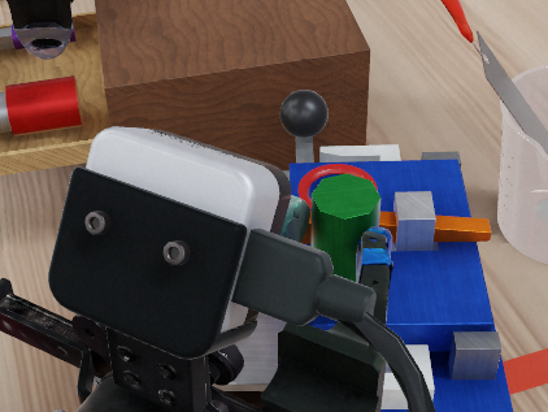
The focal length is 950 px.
### Going by depth from the camera, is the orange bar at (453, 226) the nearer one relative to the red cylinder at (48, 96)?
Options: No | Yes
Yes

### Of the point at (187, 156) and the point at (433, 364), which one is farther from the camera?
Options: the point at (433, 364) | the point at (187, 156)
the point at (433, 364)

### Between the red cylinder at (48, 96) and the orange bar at (453, 226), how far is it?
Options: 88 mm | 152 mm | 263 mm
263 mm

